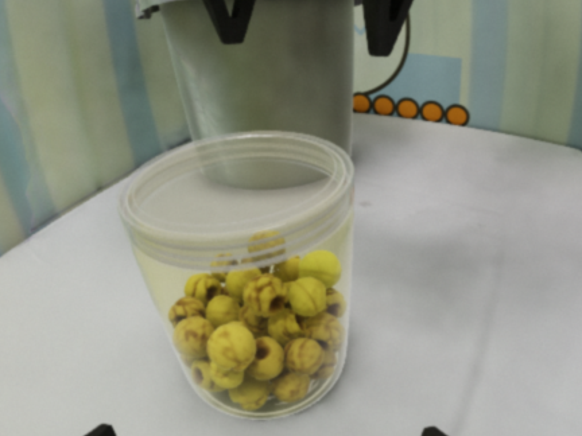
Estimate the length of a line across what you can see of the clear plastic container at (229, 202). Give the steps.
Actual size ~ 8.4 cm
Opposite edges: (120, 218), (354, 185)
Size in the image = sqrt((354 - 120)**2 + (218 - 185)**2) = 236 px
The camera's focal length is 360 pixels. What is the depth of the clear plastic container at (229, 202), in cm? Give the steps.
Depth = focal length * actual size / size in the image = 360 * 8.4 / 236 = 12.8 cm
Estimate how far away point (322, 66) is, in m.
0.330
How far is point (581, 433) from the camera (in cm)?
11.9
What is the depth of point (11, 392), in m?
0.179
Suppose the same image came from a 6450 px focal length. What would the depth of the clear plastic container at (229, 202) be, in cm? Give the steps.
Depth = focal length * actual size / size in the image = 6450 * 8.4 / 236 = 229.6 cm
